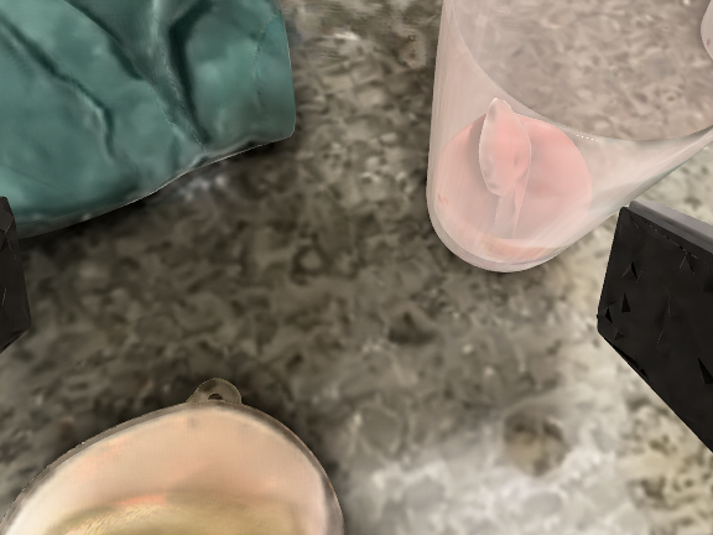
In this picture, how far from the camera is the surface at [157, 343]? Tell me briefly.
Roughly 18.3 cm.
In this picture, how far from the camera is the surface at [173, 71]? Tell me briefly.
Roughly 20.0 cm.
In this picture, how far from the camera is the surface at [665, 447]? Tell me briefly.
Roughly 17.6 cm.
